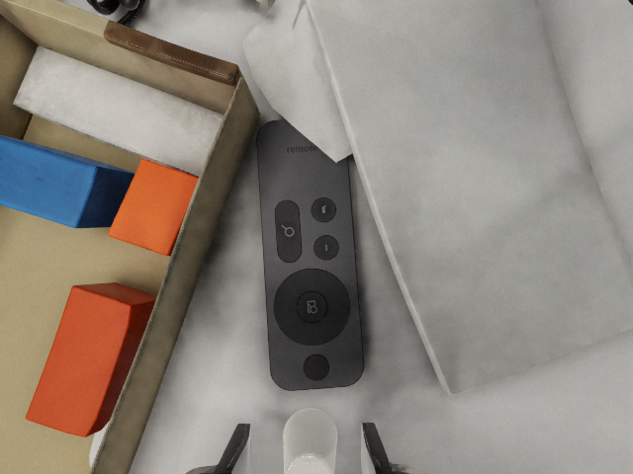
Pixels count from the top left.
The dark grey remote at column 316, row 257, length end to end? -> around 5 inches
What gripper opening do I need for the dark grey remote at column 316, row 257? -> around 2 inches
